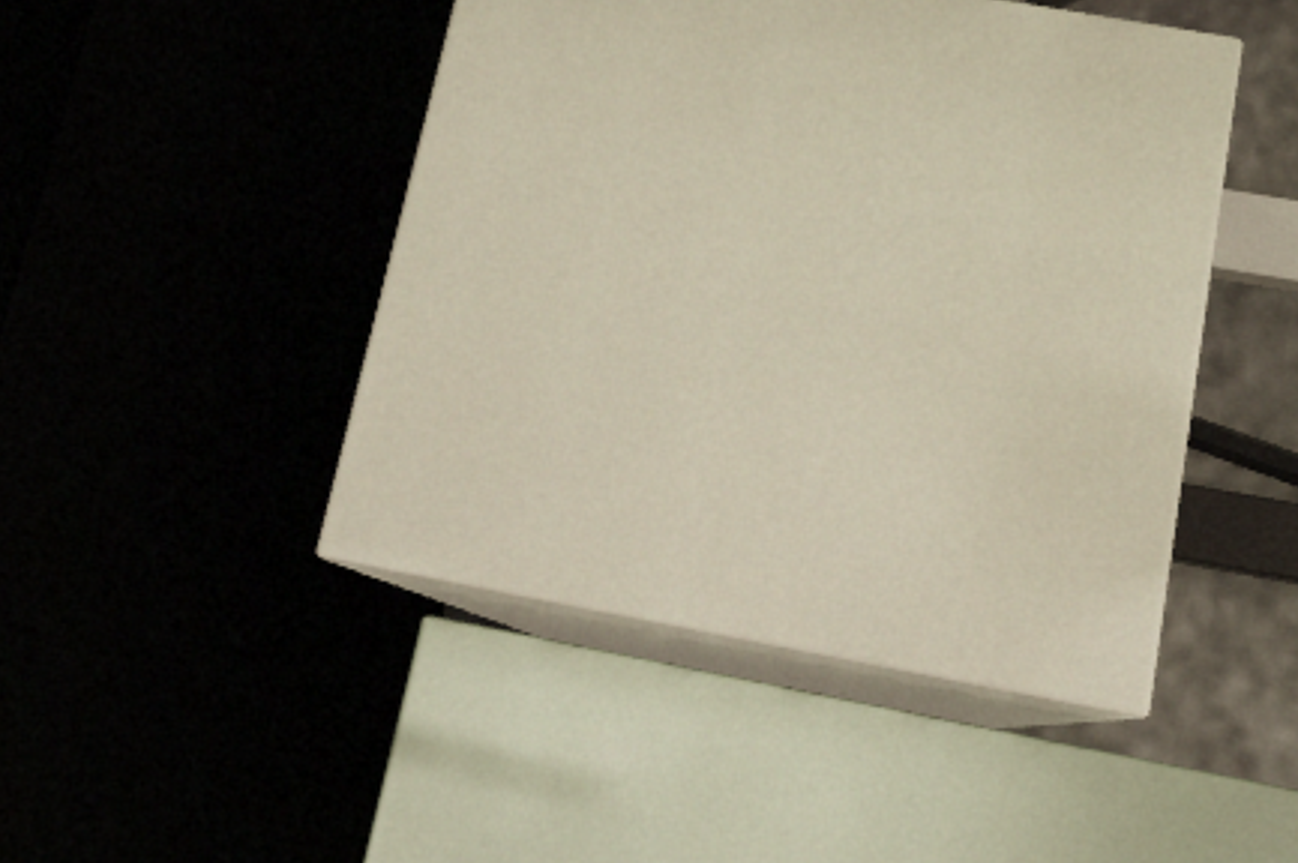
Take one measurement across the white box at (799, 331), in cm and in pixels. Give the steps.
Physical size: about 31.9 cm
Opposite edges: (386, 264), (1192, 395)
Apparent size = sqrt((1192 - 386)^2 + (395 - 264)^2) = 817 px
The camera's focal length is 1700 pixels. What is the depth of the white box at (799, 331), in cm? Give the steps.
Distance = focal length * physical size / apparent size = 1700 * 31.9 / 817 = 66.4 cm
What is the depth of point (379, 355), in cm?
66.6
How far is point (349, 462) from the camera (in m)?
0.656
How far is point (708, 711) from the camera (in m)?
0.670
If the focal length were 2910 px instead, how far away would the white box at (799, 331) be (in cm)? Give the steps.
Distance = focal length * physical size / apparent size = 2910 * 31.9 / 817 = 113.6 cm
